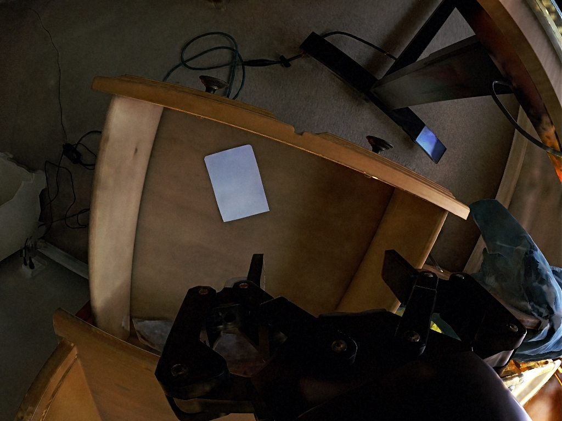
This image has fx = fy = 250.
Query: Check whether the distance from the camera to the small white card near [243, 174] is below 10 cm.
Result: nope
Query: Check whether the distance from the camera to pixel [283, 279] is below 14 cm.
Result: nope
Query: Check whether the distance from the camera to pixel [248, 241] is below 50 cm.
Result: yep
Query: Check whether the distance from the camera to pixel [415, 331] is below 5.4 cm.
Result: nope
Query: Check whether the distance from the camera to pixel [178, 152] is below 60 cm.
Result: yep
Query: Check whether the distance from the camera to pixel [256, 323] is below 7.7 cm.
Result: nope
